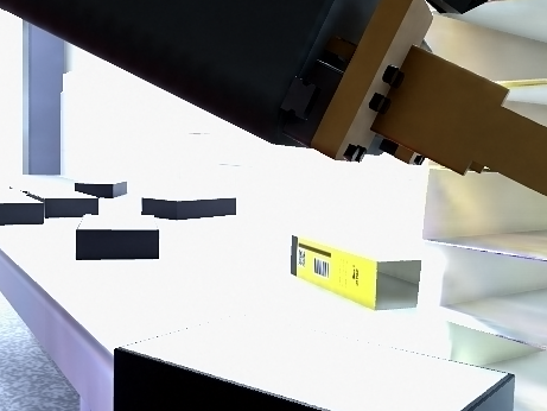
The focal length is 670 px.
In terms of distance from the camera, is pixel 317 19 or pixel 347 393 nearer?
pixel 317 19

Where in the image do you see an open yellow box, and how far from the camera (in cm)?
(355, 259), 63.0 cm

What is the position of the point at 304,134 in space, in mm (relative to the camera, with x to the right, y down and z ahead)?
(6, -15, 140)

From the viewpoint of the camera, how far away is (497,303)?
0.440m

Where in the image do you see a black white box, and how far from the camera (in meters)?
(133, 229), 0.826 meters

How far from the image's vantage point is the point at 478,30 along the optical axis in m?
0.418

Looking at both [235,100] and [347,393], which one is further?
[347,393]

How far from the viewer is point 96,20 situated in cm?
15.0

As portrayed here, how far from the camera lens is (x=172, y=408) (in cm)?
32.2

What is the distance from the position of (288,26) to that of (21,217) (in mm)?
1091

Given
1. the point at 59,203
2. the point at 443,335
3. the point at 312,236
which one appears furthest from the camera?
the point at 59,203

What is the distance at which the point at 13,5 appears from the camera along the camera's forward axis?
0.527 feet

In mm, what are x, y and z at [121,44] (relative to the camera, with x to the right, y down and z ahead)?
(-34, -36, 150)

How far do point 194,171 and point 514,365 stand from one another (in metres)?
1.572

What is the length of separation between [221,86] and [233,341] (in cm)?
24.2

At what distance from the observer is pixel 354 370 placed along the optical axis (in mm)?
321

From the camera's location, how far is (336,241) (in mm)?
716

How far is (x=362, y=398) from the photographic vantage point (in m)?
0.284
